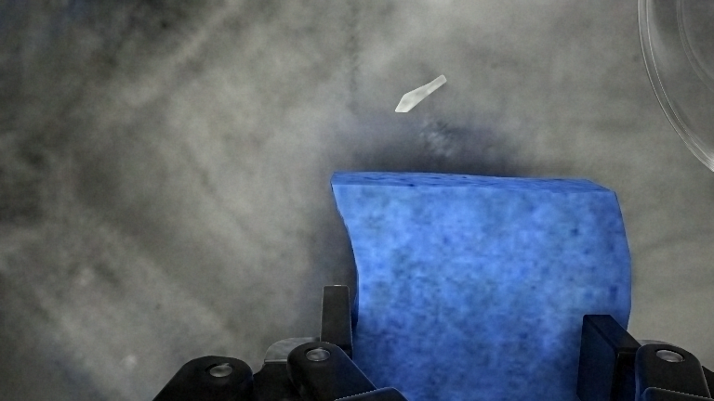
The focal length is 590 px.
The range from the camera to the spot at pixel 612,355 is 0.130 m.
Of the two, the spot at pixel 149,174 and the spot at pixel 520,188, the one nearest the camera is the spot at pixel 520,188.
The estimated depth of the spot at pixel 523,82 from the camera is 0.179 m.
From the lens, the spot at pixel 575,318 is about 0.146 m away.
